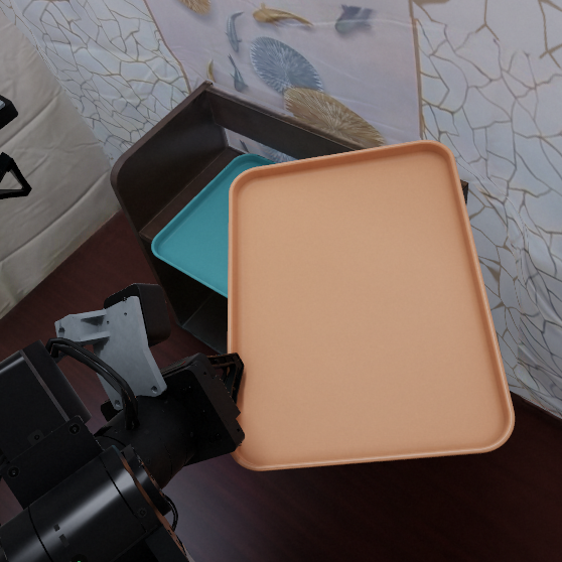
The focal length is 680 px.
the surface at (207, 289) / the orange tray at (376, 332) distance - 24in.
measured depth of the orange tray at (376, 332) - 22in.
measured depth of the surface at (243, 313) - 24in.
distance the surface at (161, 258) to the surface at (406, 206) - 15in.
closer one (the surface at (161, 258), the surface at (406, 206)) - The surface at (406, 206).
